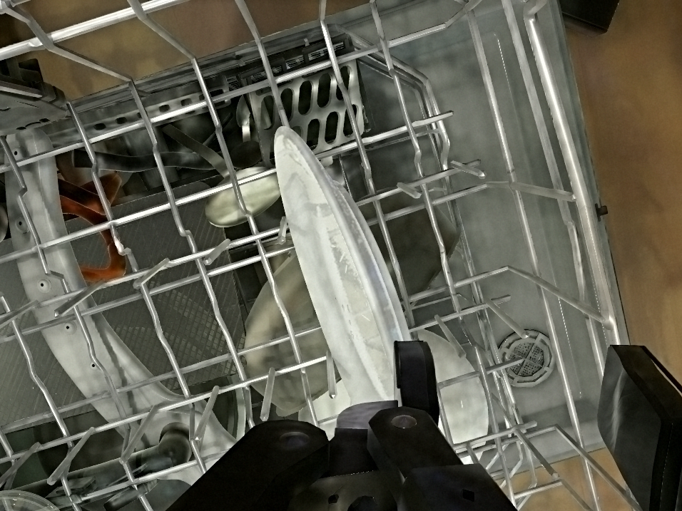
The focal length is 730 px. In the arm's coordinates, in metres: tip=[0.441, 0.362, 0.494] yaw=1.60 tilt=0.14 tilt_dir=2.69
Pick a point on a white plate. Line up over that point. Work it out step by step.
White plate: pixel (347, 281)
Going straight down, the gripper lands at: (378, 209)
Gap right in the picture ≈ -0.033 m
Gap up in the picture ≈ -0.018 m
Picture right, in the arm's axes = (cos(yaw), sin(yaw)) = (cos(1.60), sin(1.60)) = (-0.029, 1.000)
Picture up, in the arm's axes = (-sin(yaw), cos(yaw)) = (-1.000, -0.029)
Move = gap right * picture right + gap up * picture up = -0.033 * (-0.029, 1.000) + (-0.018) * (-1.000, -0.029) = (0.019, -0.032) m
New position = tip + move = (0.441, 0.362) + (0.019, -0.032) = (0.460, 0.330) m
Length of the move = sqrt(0.019^2 + (-0.032)^2) = 0.037 m
Lined up to begin with (within 0.02 m)? 0.037 >= 0.02, so no
